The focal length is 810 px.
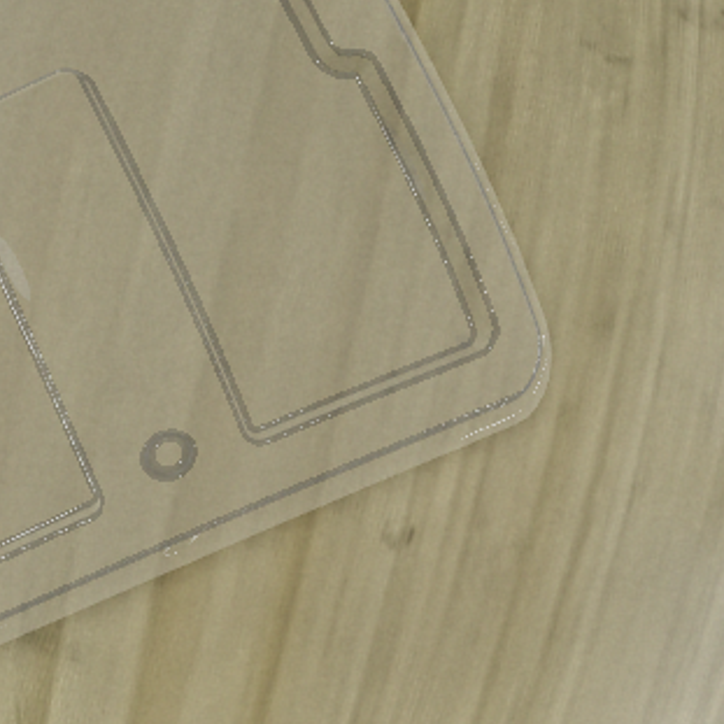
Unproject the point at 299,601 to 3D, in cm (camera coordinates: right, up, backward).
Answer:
(-1.4, -5.5, -18.2)

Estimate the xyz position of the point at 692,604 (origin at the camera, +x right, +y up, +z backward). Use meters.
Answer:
(0.093, -0.060, -0.205)

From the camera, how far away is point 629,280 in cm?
20.2

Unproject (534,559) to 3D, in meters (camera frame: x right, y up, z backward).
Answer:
(0.043, -0.047, -0.195)

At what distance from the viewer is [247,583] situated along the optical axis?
0.179 m

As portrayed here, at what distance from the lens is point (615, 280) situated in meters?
0.201

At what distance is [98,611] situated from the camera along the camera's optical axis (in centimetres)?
17.2

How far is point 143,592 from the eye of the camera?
17.4 centimetres

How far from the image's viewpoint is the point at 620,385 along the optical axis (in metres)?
0.201

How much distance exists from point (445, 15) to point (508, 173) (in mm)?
43

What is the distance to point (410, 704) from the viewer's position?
0.187m

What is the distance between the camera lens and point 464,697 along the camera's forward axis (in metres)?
0.190

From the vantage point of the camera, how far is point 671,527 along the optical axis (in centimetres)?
20.4
